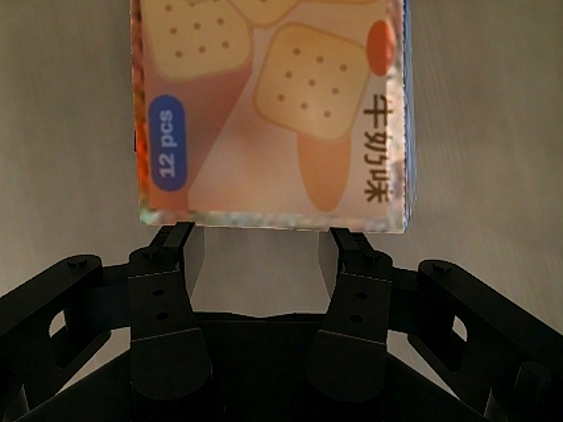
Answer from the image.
How far is the surface at <160, 187> from where the picture was taken, in cm? Number only.
13.9
How far is the surface at <336, 30> from where the picture was taken, in cm? Number only.
13.6
How far is the surface at <234, 53> from where the picture was taken, in cm? Number only.
13.7
